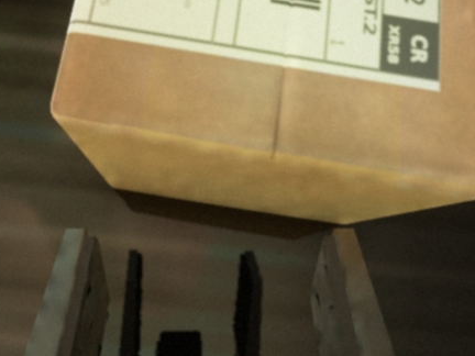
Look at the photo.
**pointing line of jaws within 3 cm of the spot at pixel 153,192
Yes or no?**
no

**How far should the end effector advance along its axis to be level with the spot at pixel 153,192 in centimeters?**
5.2 cm

